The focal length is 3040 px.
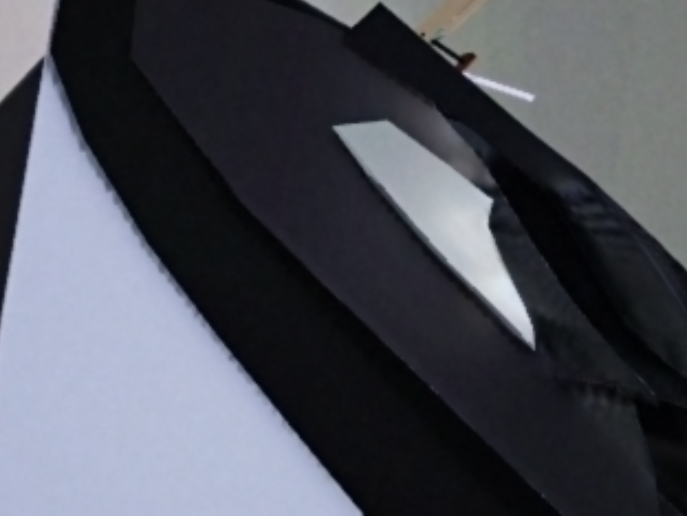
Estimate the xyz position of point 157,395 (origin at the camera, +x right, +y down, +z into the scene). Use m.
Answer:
(-0.102, 0.075, 1.659)

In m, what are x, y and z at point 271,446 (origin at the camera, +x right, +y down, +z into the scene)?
(-0.040, 0.105, 1.686)

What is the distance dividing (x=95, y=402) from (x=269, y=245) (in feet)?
0.491

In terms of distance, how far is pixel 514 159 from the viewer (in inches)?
72.02

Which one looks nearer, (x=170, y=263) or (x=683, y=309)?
(x=170, y=263)

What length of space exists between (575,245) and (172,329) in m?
0.277

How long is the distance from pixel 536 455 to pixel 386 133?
21.8 cm

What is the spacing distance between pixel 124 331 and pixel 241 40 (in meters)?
0.215

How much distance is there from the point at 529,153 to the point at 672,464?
0.208 m

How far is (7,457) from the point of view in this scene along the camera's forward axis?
1584 millimetres

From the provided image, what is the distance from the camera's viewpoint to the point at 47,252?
166.5 cm

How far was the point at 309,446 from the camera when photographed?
66.77 inches

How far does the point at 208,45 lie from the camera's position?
1771mm

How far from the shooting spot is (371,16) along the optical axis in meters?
1.850

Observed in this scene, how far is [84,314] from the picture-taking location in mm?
1658

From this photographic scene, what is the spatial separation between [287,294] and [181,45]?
0.165 meters

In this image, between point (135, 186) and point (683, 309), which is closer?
point (135, 186)

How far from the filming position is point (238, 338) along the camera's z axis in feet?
5.564

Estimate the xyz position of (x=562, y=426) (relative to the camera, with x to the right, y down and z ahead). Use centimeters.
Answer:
(12.5, 9.6, 173.3)

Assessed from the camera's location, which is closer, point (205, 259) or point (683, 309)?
point (205, 259)

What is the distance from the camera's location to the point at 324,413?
5.563 feet
